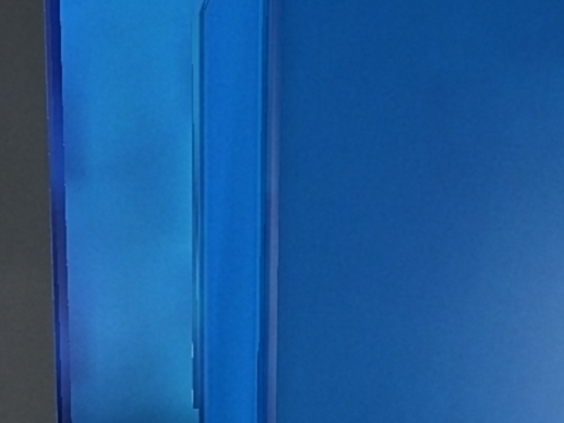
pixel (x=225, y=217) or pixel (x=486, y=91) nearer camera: pixel (x=225, y=217)
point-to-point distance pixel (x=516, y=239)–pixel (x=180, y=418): 16 cm
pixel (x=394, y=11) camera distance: 25 cm
